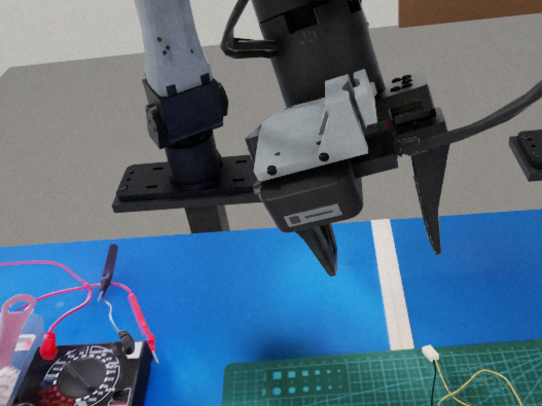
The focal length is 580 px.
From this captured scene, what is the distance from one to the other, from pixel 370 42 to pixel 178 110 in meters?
0.341

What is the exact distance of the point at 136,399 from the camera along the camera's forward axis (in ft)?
1.581

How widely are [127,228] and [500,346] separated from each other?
1.528 metres

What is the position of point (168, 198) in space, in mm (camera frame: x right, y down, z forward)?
(-127, -5, 713)

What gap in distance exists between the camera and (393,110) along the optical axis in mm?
298

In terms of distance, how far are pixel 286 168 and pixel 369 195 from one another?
5.316 feet

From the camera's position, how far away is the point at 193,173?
692mm

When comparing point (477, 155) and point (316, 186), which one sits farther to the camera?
point (477, 155)

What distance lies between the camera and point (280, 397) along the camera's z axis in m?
0.485

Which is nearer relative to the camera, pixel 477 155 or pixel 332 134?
pixel 332 134

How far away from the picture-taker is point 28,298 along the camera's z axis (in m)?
0.561

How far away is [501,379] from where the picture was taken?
47.1 centimetres

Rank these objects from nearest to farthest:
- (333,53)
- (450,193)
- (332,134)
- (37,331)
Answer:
(332,134)
(333,53)
(37,331)
(450,193)

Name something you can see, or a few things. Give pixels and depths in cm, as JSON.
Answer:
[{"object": "red test probe", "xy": [142, 321], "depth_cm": 56.2}, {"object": "black test probe", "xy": [106, 272], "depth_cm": 61.7}, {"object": "red test plug", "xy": [49, 344], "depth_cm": 50.9}]

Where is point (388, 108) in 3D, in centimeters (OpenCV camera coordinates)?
(6.0, -4.8, 29.2)

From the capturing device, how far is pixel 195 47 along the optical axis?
1.943 ft

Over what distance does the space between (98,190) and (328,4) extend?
1894 mm

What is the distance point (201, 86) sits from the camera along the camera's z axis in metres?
0.613
